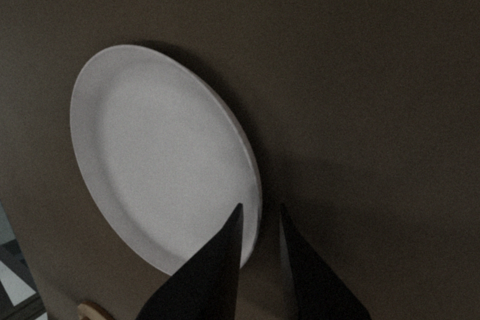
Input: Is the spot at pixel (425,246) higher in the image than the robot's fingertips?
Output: No.
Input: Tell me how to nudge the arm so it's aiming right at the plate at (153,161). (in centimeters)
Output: The offset is 9.1 cm to the left and 1.8 cm up.
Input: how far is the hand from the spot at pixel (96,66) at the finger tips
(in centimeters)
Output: 15.2 cm in a straight line.
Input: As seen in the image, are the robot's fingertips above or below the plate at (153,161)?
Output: In the image, the robot's fingertips are below the plate at (153,161).
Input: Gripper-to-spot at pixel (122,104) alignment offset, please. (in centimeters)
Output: 11.1 cm to the left and 6.2 cm up, roughly.
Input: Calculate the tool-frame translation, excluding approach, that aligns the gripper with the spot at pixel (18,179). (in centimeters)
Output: The sideways and vertical offset from the gripper's axis to the spot at pixel (18,179) is 36.4 cm to the left and 4.9 cm down.
